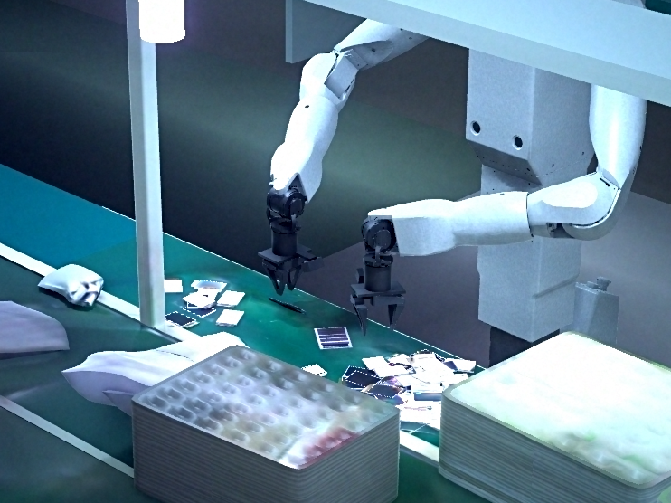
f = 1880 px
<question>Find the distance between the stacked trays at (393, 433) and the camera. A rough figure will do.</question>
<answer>342 cm.</answer>
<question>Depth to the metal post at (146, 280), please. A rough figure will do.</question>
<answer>406 cm.</answer>
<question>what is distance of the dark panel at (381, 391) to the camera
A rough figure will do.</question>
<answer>382 cm.</answer>
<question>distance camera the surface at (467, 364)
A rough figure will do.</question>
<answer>394 cm.</answer>
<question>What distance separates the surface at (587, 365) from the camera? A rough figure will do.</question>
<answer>361 cm.</answer>
